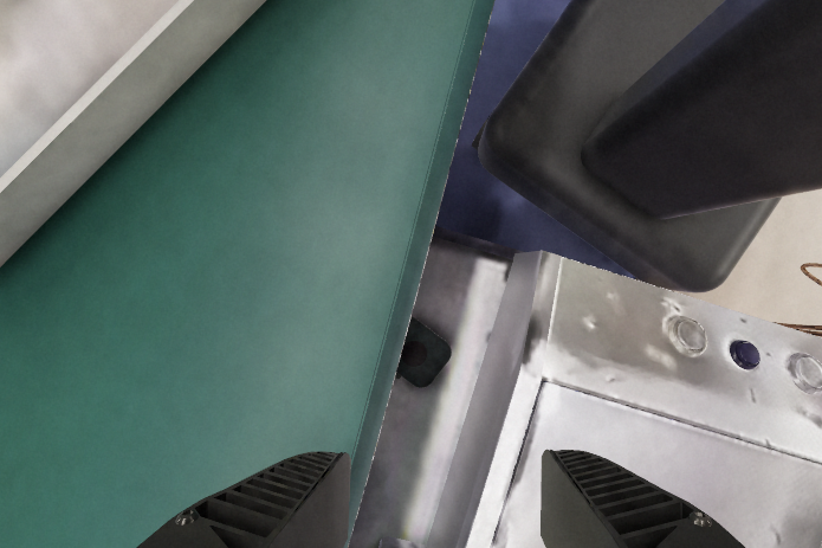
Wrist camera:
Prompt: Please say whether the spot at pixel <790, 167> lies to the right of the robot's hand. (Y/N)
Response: Y

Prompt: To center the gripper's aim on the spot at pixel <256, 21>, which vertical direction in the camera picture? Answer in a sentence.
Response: In the camera picture, the jaws need to travel toward the spot at pixel <256, 21> by going up.

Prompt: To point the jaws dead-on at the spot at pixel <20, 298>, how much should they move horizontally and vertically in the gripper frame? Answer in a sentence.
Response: To line the gripper up with the spot at pixel <20, 298> in its own frame, it should move 15.3 centimetres to the left and 5.4 centimetres up.

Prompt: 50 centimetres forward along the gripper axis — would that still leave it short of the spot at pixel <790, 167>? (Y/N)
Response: N

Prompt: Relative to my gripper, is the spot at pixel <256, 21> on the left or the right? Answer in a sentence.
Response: To grasp the spot at pixel <256, 21>, the jaws have to slide left.

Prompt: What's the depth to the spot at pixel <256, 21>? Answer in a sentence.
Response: The camera sees the spot at pixel <256, 21> at a depth of 15.2 centimetres.

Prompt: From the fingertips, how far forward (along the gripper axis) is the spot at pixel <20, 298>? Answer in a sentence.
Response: The forward offset of the spot at pixel <20, 298> from the gripper's fingertips along the tool axis is 1.9 centimetres.

